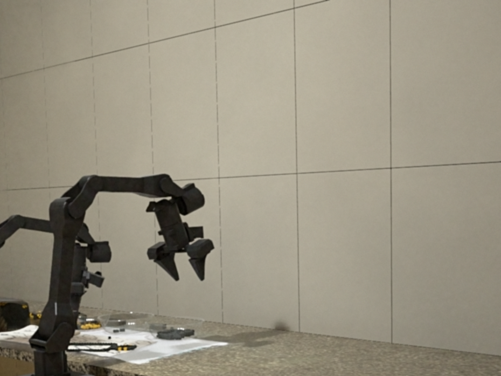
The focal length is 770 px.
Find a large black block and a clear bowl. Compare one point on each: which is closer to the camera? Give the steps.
Large black block: pixel (15, 312), depth ≈ 235.6 cm
Clear bowl: pixel (194, 324), depth ≈ 209.6 cm
Depths: 209.6 < 235.6
Closer to the camera: clear bowl
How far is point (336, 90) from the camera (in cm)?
204.9
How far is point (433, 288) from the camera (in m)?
1.90
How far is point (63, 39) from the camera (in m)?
2.83
